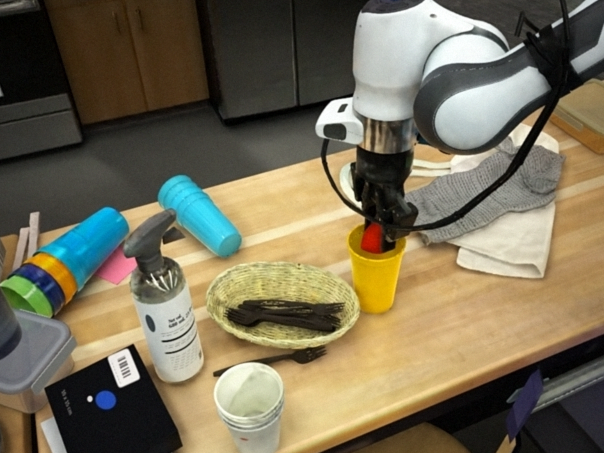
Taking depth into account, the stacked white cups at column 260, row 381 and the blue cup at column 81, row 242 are 42.1 centimetres apart.
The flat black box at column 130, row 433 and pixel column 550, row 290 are 66.2 centimetres apart.
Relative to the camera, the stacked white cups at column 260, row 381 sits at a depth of 76.1 centimetres.
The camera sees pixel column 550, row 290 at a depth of 97.0 centimetres.
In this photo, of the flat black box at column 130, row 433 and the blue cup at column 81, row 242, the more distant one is the blue cup.
